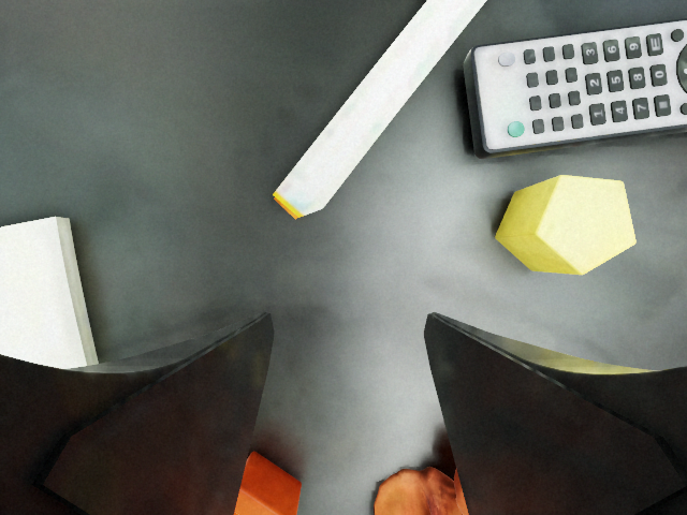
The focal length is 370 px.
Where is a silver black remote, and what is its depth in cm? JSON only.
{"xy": [573, 75], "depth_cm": 16.5}
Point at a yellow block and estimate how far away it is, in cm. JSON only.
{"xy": [552, 226], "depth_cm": 14.8}
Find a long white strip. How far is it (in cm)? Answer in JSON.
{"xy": [301, 189], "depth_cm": 18.1}
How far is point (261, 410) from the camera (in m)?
0.186
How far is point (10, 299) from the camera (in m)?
0.175
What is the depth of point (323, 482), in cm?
18.7
